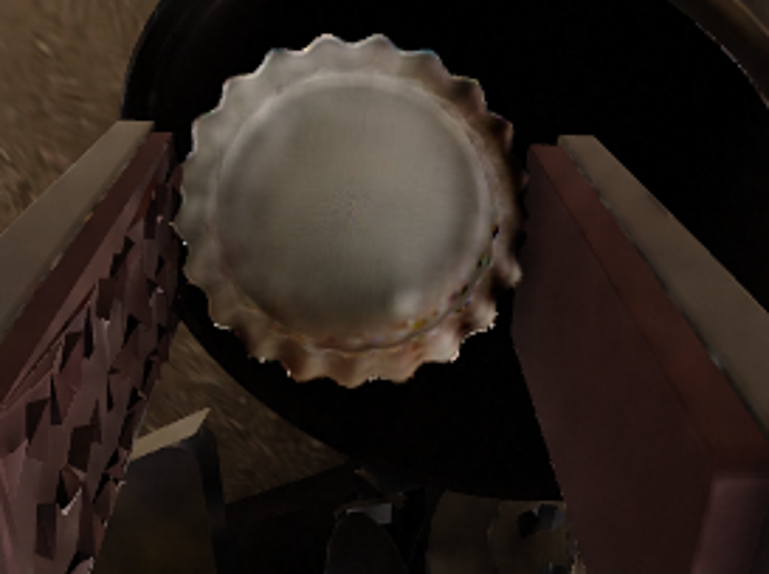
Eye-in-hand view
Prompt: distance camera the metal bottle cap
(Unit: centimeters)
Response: 9.8cm

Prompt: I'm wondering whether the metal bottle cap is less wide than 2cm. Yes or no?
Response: No

